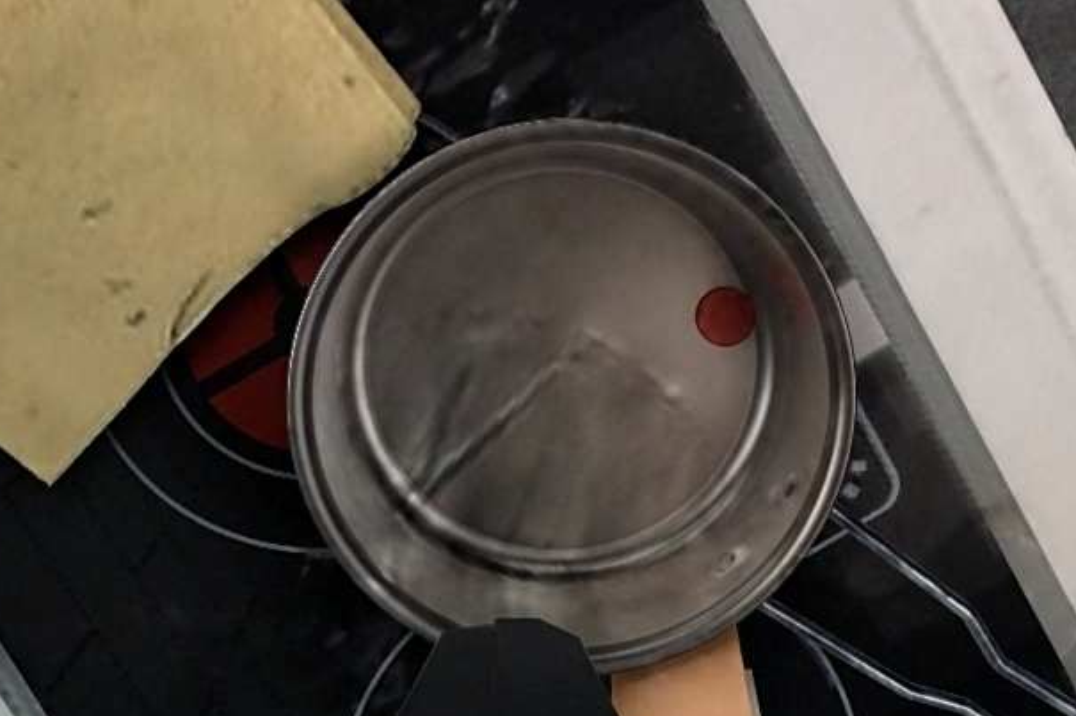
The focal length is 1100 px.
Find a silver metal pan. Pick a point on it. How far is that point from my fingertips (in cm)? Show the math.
Where the fingertips would meet: at (516, 702), depth ~ 15.4 cm
Silver metal pan: at (575, 359), depth ~ 21.5 cm
Forward = object depth - fingertip depth = 21.5 - 15.4 = 6.1 cm
Right of the fingertips ~ 1.0 cm
Down from the fingertips ~ -3.9 cm
Distance = sqrt(forward**2 + right**2 + down**2) = sqrt(6.1**2 + 1.0**2 + (-3.9)**2) = 7.3 cm
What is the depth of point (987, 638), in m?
0.198
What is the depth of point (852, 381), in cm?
18.8
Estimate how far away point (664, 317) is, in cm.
21.5
